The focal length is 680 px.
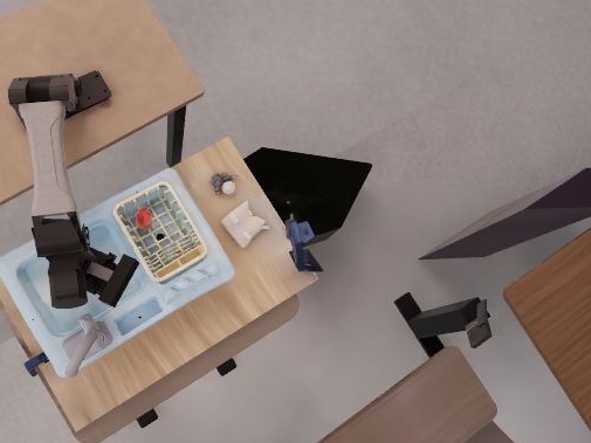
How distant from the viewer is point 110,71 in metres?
1.58

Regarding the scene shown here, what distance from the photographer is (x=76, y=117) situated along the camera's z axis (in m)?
1.54

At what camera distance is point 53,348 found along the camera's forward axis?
132.1 cm

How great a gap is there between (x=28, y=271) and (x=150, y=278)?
24.8 centimetres

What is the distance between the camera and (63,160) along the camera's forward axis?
1099 mm

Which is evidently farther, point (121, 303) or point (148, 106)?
point (148, 106)

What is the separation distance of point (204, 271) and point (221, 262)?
0.04 metres

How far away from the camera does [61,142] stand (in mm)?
1098

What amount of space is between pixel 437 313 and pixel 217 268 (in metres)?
0.89

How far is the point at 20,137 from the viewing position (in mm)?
1510

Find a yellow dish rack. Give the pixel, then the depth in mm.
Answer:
(180, 263), 1395 mm

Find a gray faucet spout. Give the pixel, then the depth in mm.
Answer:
(81,353), 1175 mm

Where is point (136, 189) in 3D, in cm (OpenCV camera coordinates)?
(-33.0, -6.6, 141.9)

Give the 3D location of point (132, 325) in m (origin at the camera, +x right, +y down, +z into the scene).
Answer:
(-0.330, 0.211, 1.394)

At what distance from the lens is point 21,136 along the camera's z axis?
151.1 cm

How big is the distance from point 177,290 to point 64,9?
731 millimetres

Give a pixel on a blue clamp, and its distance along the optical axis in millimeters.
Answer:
(303, 261), 1529 millimeters

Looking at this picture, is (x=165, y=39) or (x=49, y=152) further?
(x=165, y=39)

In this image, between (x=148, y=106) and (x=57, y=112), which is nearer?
(x=57, y=112)

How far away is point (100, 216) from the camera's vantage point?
1.39 m
